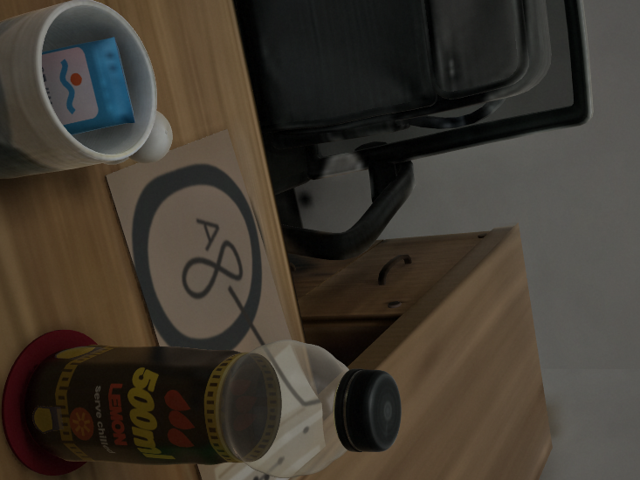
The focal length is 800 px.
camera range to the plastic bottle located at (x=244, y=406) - 15.8 inches
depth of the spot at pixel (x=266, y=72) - 51.2 inches
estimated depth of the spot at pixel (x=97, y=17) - 17.9 inches
